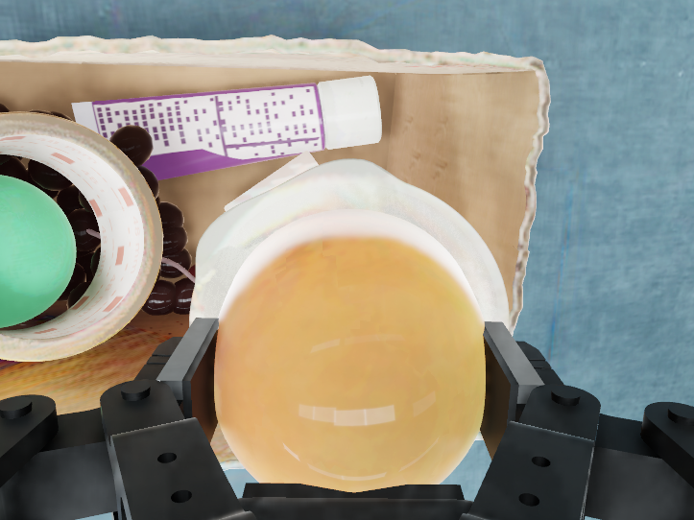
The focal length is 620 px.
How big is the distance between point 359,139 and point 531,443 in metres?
0.237

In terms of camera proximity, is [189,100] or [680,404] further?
[189,100]

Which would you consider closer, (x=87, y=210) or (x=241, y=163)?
(x=87, y=210)

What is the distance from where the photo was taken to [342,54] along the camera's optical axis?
7.10 inches

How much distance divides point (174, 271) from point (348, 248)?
0.202 meters

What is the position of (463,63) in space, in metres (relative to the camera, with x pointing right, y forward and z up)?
(0.034, 0.183, 0.058)

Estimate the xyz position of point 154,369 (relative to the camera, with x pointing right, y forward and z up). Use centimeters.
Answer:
(-4.1, 13.1, -2.3)

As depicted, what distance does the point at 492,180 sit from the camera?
22.1cm

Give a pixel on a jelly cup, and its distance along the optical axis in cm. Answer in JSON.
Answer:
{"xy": [396, 319], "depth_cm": 12.5}

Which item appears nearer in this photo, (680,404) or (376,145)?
(680,404)

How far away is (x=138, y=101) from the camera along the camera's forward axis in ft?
0.985

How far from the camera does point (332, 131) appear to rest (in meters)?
0.301

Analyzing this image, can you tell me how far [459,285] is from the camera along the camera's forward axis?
0.145 metres

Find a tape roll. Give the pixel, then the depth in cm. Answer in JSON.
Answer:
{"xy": [91, 156], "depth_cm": 24.0}

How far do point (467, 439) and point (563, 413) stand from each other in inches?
1.35

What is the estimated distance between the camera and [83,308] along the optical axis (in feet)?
0.858

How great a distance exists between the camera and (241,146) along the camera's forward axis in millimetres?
302

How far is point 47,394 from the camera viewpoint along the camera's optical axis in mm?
237
